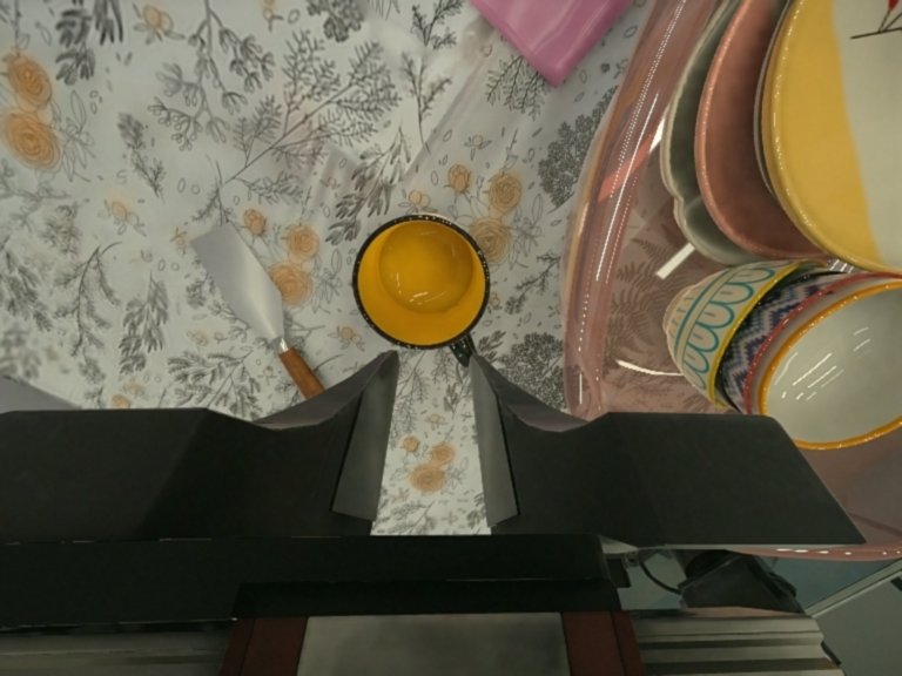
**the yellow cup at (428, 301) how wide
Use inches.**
Approximately 3.4 in.

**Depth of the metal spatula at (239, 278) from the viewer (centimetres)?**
The camera is 27.9 cm from the metal spatula at (239, 278).

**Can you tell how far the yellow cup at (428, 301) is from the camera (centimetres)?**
Around 28.6 cm.

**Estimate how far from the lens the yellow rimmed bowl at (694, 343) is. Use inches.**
Approximately 9.3 in.

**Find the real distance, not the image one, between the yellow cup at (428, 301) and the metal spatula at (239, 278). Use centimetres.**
About 16.8 cm, straight-line.

